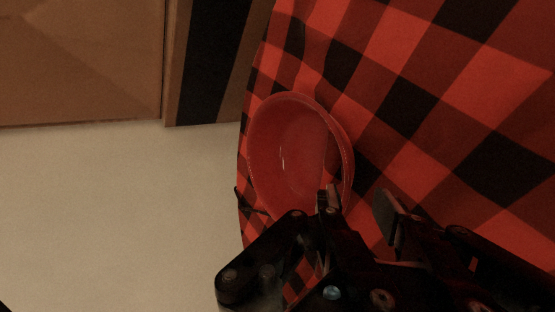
The spot at <198, 246> is less than 0.3 meters from camera, true? Yes or no?
=> No
what is distance of the spot at <110, 19> to the camera
Answer in a sentence.
=> From the viewpoint of this photo, the spot at <110, 19> is 0.501 meters away.
Need to know how much deeper the spot at <152, 165> is than the spot at <436, 279>. Answer in a sentence.
=> How much farther the spot at <152, 165> is than the spot at <436, 279> from the camera: 0.607 meters.
Determine whether the spot at <270, 307> is positioned at a distance of less than 0.05 meters from the camera. Yes or no?
=> No
Which lies at the greater depth: the spot at <517, 74> or the spot at <336, 95>? Answer in a sentence.
=> Seen from the camera, of the spot at <517, 74> and the spot at <336, 95> the further one is the spot at <336, 95>.
Report the point-to-point distance between the spot at <152, 165> and the spot at <198, 246>. Answer in a sentence.
=> From the spot at <152, 165> to the spot at <198, 246> it is 0.285 meters.
